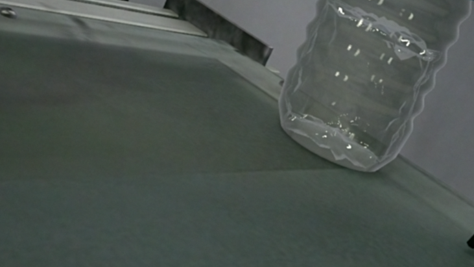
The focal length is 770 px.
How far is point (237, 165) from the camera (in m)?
0.29
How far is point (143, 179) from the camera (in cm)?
24.8
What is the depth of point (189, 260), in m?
0.21
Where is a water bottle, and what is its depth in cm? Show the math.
Location: (364, 75)
Edges: (315, 11), (436, 72)
Size in the image = sqrt((436 - 315)^2 + (72 - 11)^2) = 136 px
Physical size ≈ 5.9 cm
Distance = focal length * physical size / size in the image = 770 * 5.9 / 136 = 33.4 cm
